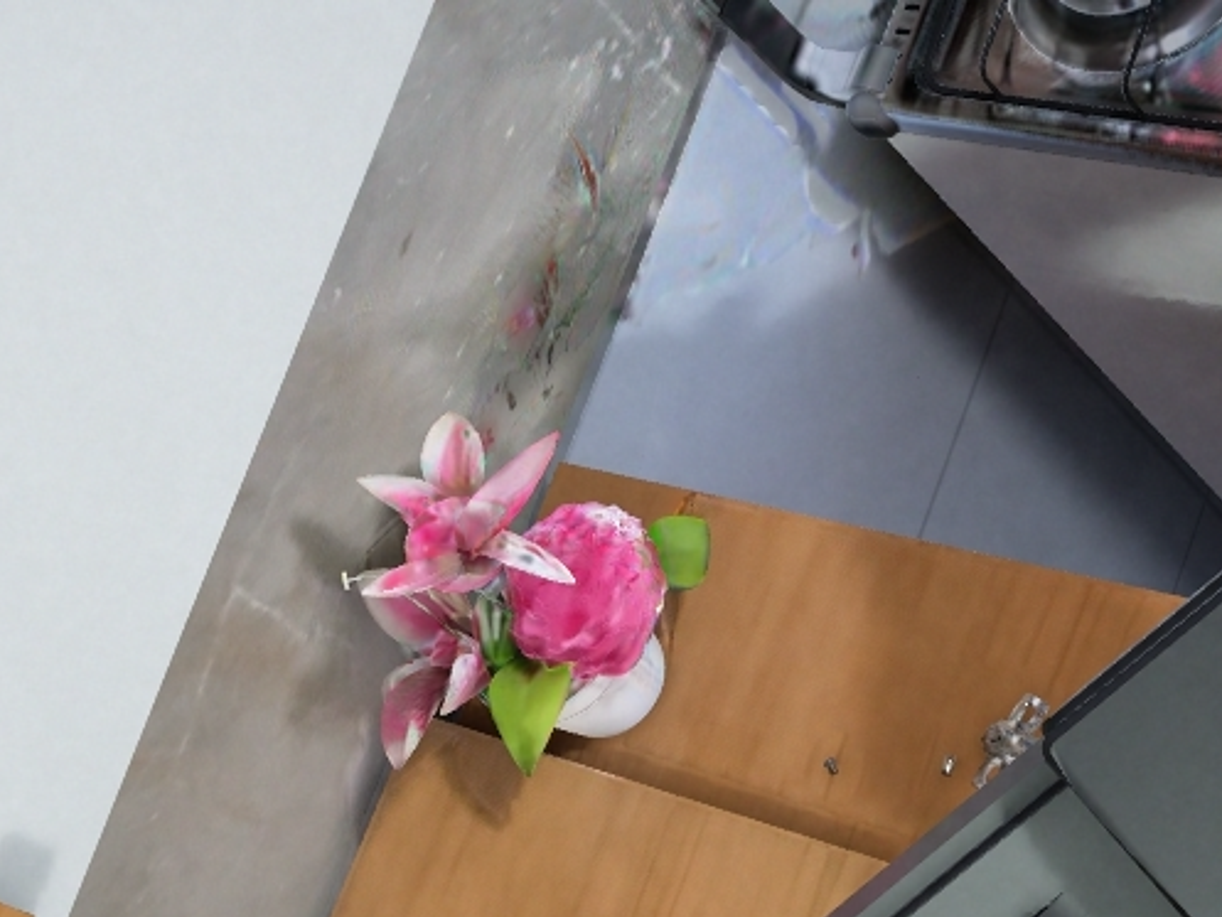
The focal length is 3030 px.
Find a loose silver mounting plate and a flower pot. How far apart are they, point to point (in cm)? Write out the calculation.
Loose silver mounting plate: at (1016, 733), depth ~ 136.9 cm
Flower pot: at (566, 665), depth ~ 140.4 cm
Difference in the image plane ~ 20.4 cm
Depth difference = 140.4 - 136.9 = 3.5 cm
Straight-line distance = sqrt(difference in the image plane**2 + depth difference**2) = sqrt(20.4**2 + 3.5**2) = 20.7 cm
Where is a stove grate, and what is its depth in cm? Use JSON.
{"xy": [928, 67], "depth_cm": 158.7}
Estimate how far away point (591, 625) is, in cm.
139.8
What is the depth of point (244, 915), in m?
1.482
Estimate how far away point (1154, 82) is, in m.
1.519
